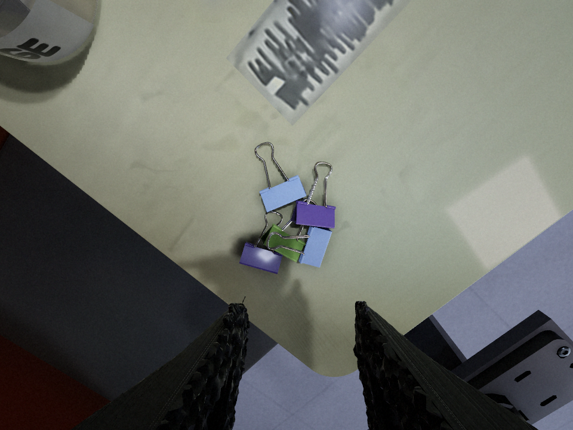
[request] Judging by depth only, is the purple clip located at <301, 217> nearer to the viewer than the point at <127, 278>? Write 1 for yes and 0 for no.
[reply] 1
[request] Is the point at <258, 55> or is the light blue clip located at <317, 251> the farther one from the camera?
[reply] The light blue clip located at <317, 251>
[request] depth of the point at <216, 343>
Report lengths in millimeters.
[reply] 67 millimeters
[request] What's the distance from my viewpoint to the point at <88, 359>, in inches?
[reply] 25.7 inches
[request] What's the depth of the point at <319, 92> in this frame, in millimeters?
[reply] 183 millimeters
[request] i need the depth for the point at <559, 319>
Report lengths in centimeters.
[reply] 108.3 centimeters
